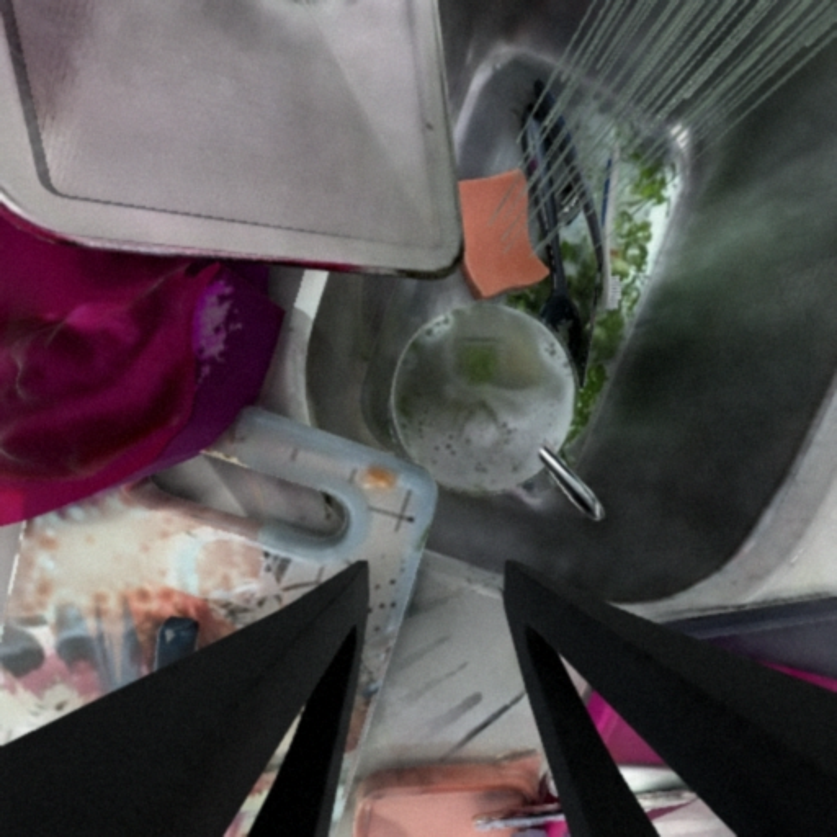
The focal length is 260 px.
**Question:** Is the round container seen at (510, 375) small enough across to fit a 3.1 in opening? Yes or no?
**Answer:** no

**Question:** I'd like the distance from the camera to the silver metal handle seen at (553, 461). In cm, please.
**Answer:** I'd estimate 24.7 cm.

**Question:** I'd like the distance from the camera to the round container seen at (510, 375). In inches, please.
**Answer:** About 9.6 in.

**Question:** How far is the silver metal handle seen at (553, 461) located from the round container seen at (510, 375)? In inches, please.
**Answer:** Roughly 3.5 in in a straight line.

